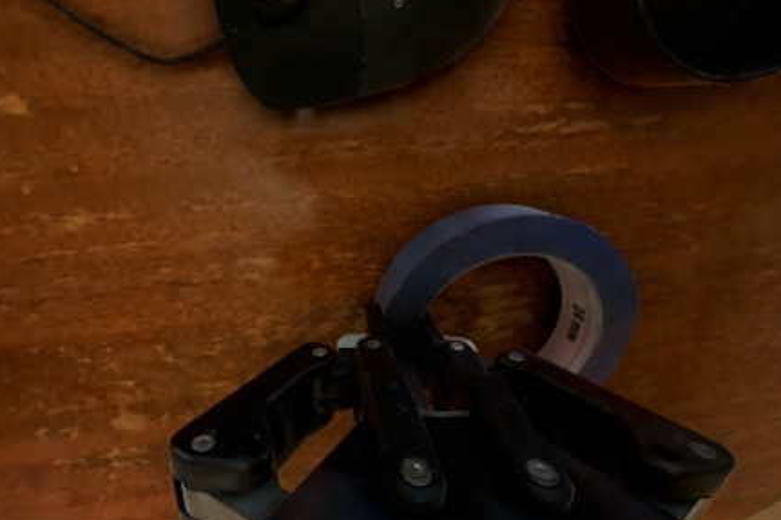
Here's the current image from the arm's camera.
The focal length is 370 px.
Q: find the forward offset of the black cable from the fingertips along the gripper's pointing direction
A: The along-axis distance from the fingertips to the black cable works out to 0.015 m.
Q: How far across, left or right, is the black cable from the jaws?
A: To line the gripper up with the black cable, it needs to move 0.107 m left.
